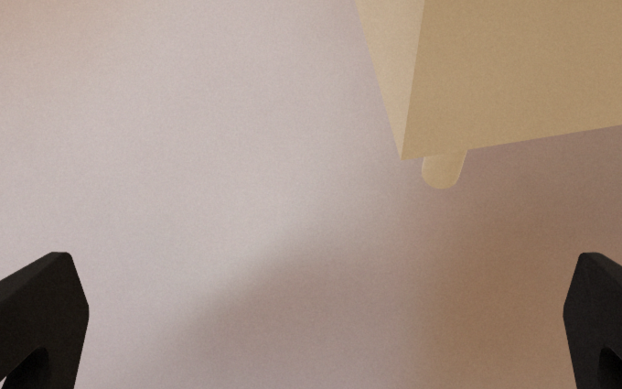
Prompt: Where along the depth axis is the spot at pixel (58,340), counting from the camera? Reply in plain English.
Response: 4 in from the camera.

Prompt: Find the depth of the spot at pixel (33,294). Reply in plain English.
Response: Roughly 3 in from the viewpoint.

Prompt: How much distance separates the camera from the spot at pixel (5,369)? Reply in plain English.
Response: That's 3 in.

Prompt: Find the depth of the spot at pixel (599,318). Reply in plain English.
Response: Maybe 4 in.

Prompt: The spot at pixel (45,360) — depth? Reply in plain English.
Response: The depth is 4 in.

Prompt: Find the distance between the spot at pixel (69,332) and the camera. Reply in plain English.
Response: 4 in from the camera.

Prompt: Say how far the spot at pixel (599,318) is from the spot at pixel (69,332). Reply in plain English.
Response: Roughly 3 in in a straight line.

